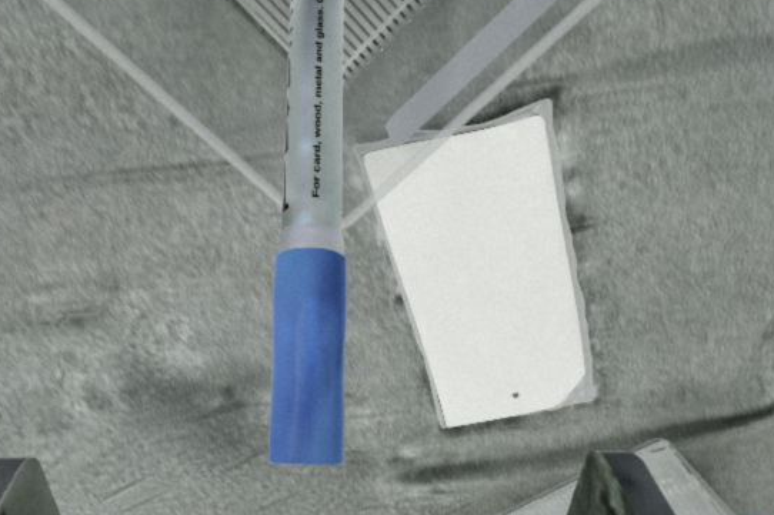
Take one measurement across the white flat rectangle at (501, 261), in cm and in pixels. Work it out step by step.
Actual span: about 7.1 cm
Opposite edges: (397, 279), (573, 250)
Span in the image = sqrt((573 - 397)^2 + (279 - 250)^2) = 178 px
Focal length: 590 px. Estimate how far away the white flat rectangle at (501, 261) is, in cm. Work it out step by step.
Depth = focal length * actual span / span in the image = 590 * 7.1 / 178 = 23.5 cm
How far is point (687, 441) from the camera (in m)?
0.295
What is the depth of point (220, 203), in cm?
23.2
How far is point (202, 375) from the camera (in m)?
0.277
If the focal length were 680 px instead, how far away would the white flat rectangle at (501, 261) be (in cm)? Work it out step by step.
Depth = focal length * actual span / span in the image = 680 * 7.1 / 178 = 27.1 cm
